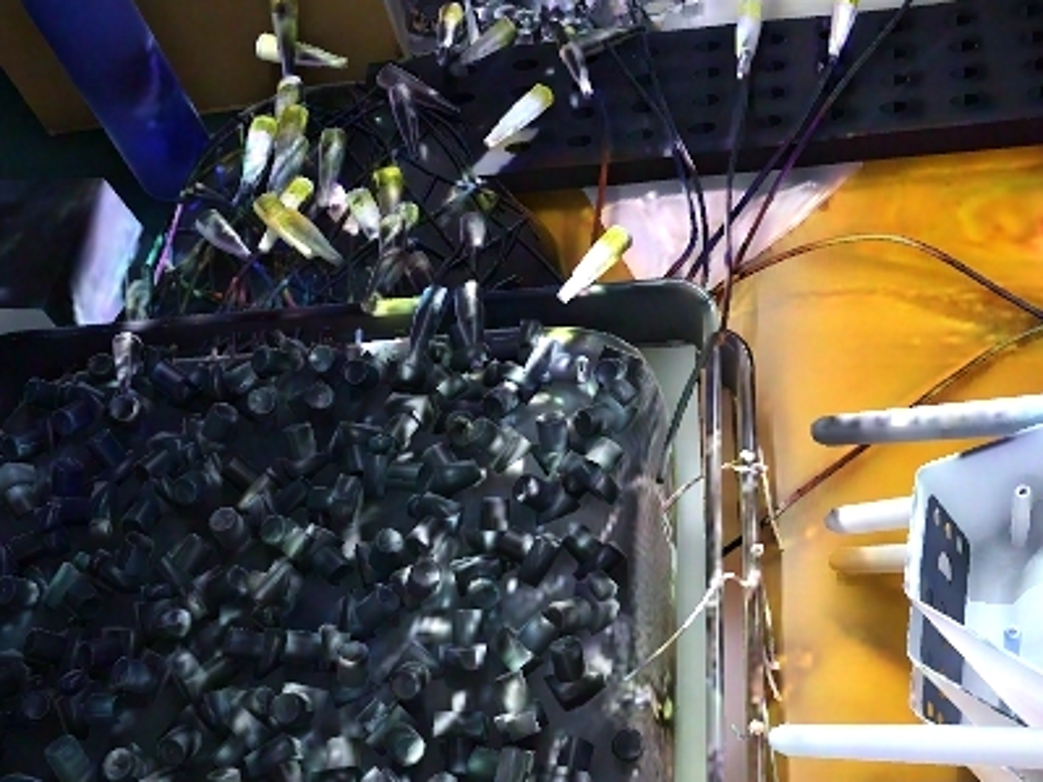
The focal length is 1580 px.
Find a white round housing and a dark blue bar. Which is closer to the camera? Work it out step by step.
White round housing: at (1039, 629), depth ≈ 59.2 cm
Dark blue bar: at (145, 82), depth ≈ 88.0 cm
Comparison: 59.2 < 88.0
Closer: white round housing
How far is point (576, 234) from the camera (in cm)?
89.4
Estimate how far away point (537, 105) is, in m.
0.89
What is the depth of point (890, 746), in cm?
56.9
